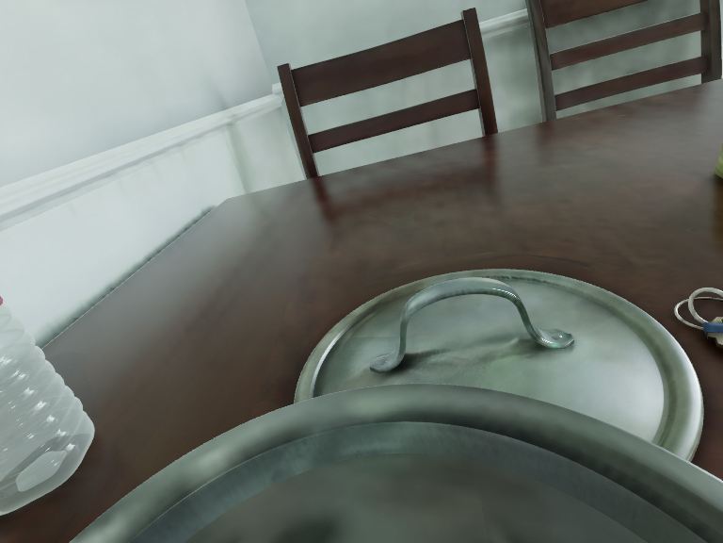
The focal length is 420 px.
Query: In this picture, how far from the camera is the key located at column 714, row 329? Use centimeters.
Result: 19.6 centimeters
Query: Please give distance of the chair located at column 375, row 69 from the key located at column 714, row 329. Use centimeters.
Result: 80.6 centimeters
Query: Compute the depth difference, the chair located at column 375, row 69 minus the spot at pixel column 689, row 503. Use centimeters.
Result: 78.6 centimeters
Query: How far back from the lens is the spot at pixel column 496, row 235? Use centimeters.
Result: 35.1 centimeters
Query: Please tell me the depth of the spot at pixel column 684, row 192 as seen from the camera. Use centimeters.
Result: 33.2 centimeters
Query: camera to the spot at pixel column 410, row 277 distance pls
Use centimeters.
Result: 32.5 centimeters
